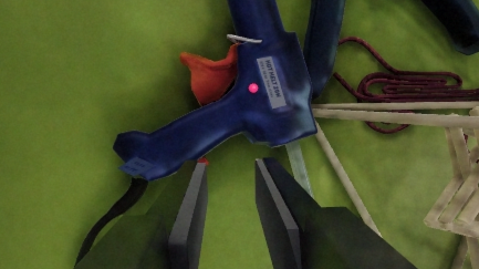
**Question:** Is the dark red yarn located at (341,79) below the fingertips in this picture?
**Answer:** no

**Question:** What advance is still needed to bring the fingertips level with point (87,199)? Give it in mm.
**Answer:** 41 millimetres

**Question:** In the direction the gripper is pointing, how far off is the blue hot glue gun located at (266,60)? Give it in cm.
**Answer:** 5.7 centimetres

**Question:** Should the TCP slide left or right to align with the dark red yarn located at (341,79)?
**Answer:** right

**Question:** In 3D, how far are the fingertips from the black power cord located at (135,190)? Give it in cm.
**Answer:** 6.1 centimetres

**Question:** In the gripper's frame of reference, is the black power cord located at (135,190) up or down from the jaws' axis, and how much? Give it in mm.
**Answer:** down: 19 millimetres

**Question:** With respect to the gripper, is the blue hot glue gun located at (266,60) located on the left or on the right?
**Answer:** right

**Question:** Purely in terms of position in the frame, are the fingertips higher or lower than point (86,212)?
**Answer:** higher

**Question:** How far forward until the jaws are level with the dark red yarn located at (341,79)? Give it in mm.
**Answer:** 87 millimetres

